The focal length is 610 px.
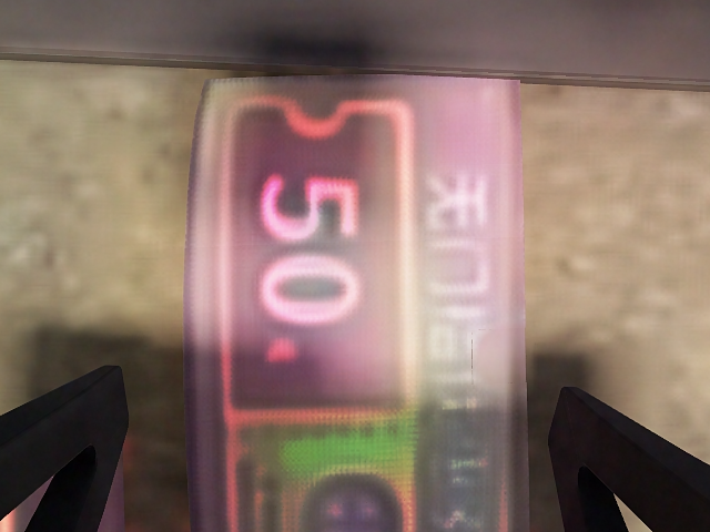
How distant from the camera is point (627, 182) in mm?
134

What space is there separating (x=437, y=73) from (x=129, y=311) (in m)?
0.08

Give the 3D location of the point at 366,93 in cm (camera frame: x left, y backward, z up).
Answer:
(-0.2, -13.0, 3.7)

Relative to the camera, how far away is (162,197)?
131mm

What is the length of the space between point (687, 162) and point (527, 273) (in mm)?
44

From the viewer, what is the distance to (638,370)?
0.13m

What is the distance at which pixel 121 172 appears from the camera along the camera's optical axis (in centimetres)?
13.1

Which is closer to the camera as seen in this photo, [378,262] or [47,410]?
[47,410]

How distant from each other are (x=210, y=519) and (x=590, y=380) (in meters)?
0.09

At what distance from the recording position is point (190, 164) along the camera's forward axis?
0.422 ft

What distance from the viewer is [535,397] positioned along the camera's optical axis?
5.26 inches

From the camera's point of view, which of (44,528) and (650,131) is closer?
(44,528)

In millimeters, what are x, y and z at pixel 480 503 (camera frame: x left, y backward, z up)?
(-27, -131, -52)

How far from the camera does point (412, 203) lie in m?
0.13

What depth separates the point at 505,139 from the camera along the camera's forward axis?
0.13 meters

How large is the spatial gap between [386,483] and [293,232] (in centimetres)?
5.7

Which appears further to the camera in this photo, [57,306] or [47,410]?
[57,306]
